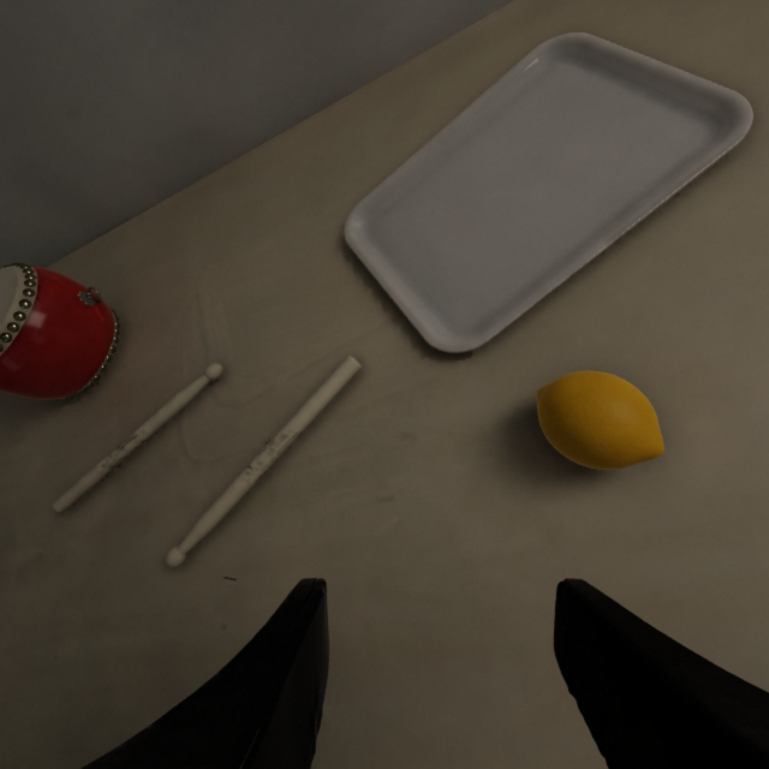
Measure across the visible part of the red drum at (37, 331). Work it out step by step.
Physical size ≈ 13.4 cm
Endpoints: (12, 394), (61, 274)
Apparent size = √((61 − 12)² + (394 − 274)²) = 130 px
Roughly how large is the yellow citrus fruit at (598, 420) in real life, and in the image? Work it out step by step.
Physical size ≈ 5.3 cm
Endpoints: (586, 371), (610, 469)
Apparent size = √((610 − 586)² + (469 − 371)²) = 101 px
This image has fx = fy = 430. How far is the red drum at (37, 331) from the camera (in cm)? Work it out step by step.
Depth = focal length × physical size / apparent size = 430 × 13.4 / 130 = 44.3 cm
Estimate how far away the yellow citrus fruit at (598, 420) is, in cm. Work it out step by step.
Depth = focal length × physical size / apparent size = 430 × 5.3 / 101 = 22.6 cm
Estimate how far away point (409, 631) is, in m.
0.265
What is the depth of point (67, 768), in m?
0.333
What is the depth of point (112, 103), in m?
0.462
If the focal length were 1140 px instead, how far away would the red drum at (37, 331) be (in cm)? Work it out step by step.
Depth = focal length × physical size / apparent size = 1140 × 13.4 / 130 = 117.5 cm
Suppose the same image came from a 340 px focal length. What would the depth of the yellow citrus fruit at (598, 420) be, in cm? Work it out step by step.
Depth = focal length × physical size / apparent size = 340 × 5.3 / 101 = 17.8 cm
